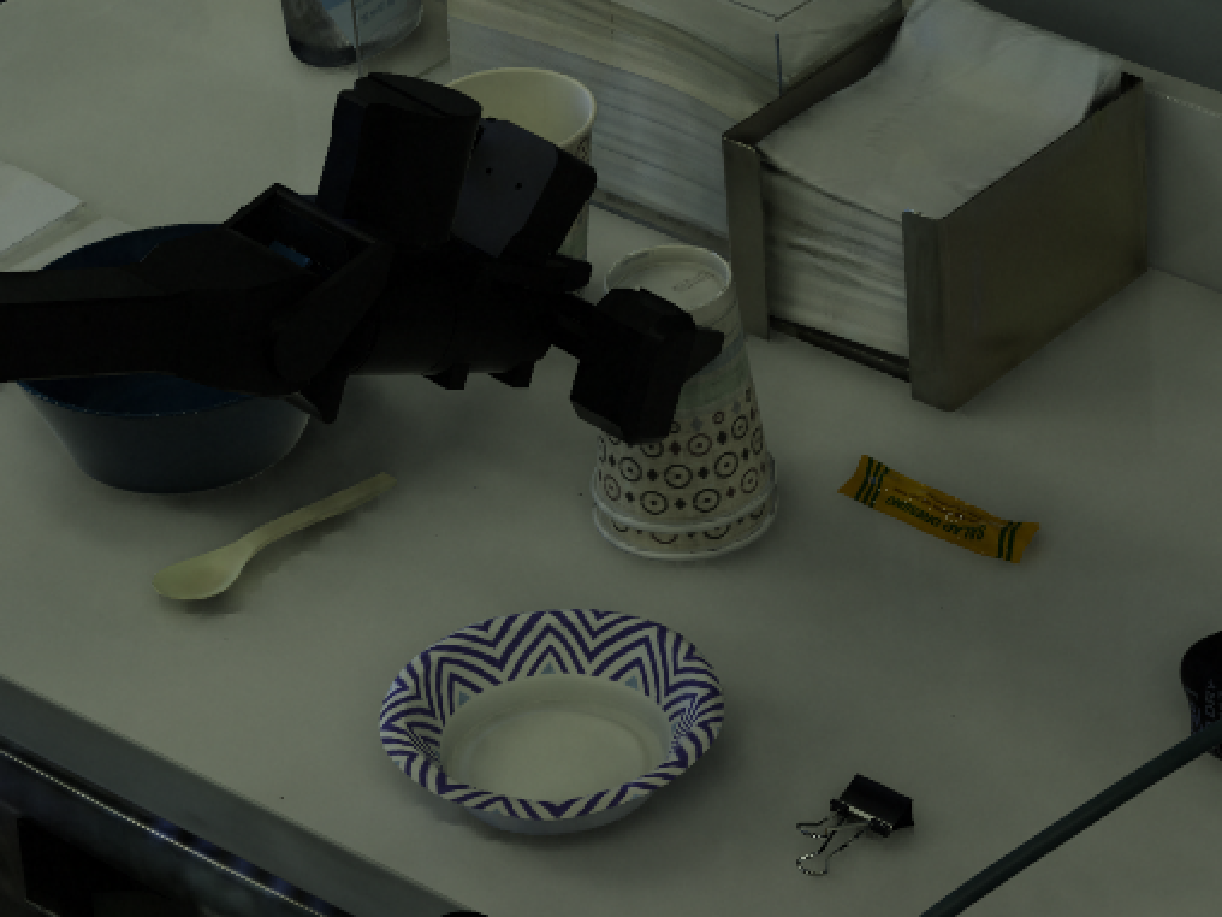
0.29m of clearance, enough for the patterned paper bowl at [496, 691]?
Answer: yes
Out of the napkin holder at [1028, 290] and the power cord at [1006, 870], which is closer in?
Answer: power cord
